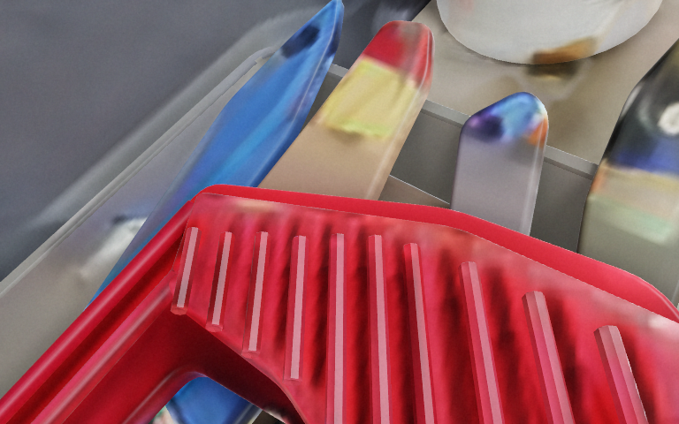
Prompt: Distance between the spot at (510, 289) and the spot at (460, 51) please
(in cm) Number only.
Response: 18.5

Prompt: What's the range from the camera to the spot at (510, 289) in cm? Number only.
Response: 9.6

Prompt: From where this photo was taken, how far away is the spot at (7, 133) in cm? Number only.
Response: 15.4

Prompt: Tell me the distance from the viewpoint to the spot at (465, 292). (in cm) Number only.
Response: 9.1

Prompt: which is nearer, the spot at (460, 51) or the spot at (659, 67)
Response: spot at (659, 67)

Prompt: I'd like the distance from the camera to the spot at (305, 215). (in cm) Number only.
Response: 12.6

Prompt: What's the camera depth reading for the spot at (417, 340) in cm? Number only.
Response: 9.0

